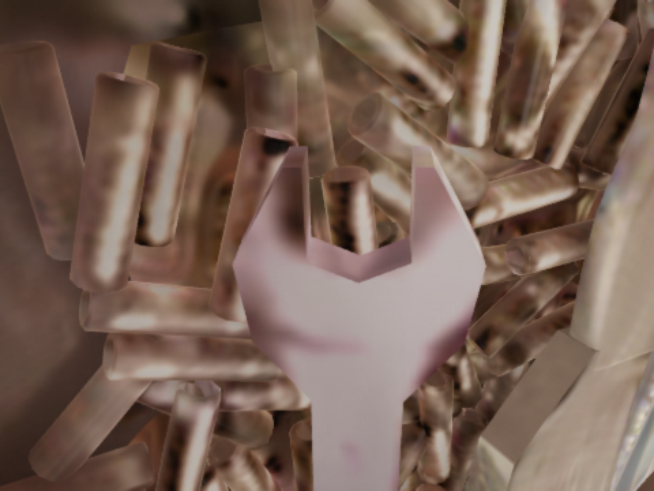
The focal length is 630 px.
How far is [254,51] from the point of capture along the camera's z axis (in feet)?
0.343

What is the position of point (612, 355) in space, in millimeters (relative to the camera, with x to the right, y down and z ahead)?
(64, 25, 139)

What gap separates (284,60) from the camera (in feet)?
0.335

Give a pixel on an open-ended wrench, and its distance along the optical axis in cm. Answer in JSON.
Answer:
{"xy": [316, 308], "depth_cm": 6.7}

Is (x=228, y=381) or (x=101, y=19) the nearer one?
(x=101, y=19)

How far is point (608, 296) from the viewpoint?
131 mm

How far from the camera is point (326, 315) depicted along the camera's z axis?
0.222 feet

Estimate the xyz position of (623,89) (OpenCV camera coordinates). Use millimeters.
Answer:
(64, -34, 132)

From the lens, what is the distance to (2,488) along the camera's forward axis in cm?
10.9

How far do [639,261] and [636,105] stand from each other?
33 mm

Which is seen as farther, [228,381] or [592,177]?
[592,177]

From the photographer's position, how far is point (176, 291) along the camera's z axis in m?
0.107

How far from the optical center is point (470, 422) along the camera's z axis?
0.159m

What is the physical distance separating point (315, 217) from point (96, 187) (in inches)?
1.81

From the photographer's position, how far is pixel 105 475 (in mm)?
113

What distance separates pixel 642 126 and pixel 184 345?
0.100 meters

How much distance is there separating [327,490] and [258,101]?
59 mm

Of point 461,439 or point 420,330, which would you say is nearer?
point 420,330
